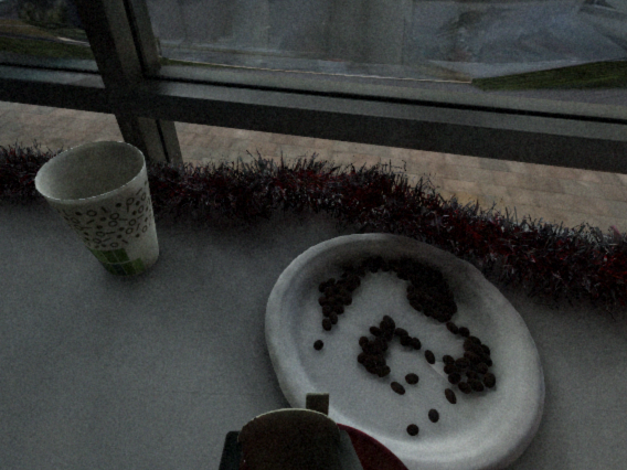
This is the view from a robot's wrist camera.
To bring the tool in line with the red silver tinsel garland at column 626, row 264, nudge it right.
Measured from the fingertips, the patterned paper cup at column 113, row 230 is twenty-four centimetres away.
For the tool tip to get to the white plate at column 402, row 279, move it thirteen centimetres right, three centimetres up and twenty-three centimetres forward.
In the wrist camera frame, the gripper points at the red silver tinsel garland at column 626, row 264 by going up.
